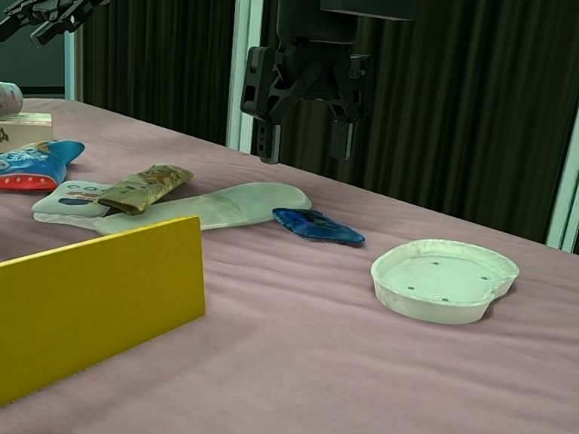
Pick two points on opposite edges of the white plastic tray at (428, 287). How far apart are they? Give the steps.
Actual size: about 12.8 cm
Opposite edges: (370, 269), (506, 292)
Size in the image = sqrt((506 - 370)^2 + (292 - 269)^2) = 138 px
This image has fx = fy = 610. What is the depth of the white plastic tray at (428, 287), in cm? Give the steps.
Distance = focal length * actual size / size in the image = 610 * 12.8 / 138 = 56.6 cm
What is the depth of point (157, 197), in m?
0.691
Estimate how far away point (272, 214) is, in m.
0.699
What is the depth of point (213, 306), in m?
0.476
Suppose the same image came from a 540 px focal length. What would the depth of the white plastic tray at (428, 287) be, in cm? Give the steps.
Distance = focal length * actual size / size in the image = 540 * 12.8 / 138 = 50.1 cm
